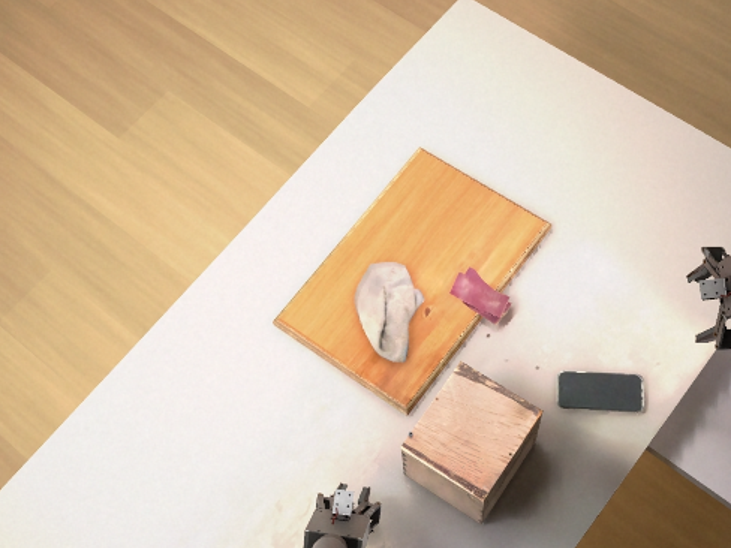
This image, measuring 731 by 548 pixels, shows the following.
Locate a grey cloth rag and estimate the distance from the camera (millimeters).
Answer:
[393, 306], 1945 millimeters

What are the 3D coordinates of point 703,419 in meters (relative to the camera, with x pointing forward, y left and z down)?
(1.963, -0.581, 0.251)

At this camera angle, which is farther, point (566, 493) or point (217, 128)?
point (217, 128)

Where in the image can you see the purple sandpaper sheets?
(490, 298)

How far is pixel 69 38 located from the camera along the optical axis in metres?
3.147

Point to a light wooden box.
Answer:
[436, 482]

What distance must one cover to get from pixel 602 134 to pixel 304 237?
588 mm

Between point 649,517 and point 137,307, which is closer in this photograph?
point 649,517

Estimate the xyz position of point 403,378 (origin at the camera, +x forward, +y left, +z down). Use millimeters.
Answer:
(1898, -64, 175)

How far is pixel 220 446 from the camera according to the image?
1.888m

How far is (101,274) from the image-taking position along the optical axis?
2802mm

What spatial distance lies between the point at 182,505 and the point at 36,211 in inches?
51.23

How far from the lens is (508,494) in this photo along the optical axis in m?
1.823

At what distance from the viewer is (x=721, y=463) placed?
6.322 feet

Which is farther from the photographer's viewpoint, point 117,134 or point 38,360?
point 117,134

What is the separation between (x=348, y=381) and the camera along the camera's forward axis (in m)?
1.928

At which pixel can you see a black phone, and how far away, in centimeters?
[628, 397], 187.2 centimeters

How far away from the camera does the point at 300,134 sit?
2953mm

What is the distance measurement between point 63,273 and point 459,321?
1267 mm

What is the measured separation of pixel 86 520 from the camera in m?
1.846

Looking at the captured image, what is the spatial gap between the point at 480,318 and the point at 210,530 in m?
0.576

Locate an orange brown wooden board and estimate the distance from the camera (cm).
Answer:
(439, 234), 201.6 cm
